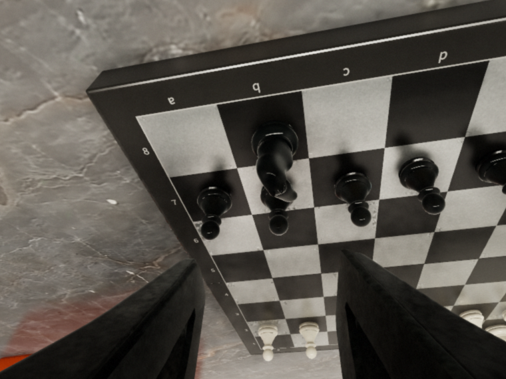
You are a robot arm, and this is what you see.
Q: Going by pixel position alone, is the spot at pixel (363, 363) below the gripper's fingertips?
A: Yes.
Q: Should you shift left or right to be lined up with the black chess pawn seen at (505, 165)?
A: Right for the black chess pawn seen at (505, 165).
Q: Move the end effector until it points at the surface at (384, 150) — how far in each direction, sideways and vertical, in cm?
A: Move the gripper 5cm to the right and 2cm up.
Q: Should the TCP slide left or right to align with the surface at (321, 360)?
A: Right, that's it.
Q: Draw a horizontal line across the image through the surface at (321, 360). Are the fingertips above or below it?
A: In the image, the fingertips are above the surface at (321, 360).
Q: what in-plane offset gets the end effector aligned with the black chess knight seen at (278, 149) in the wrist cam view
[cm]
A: Shift it 0cm to the right and 2cm up.
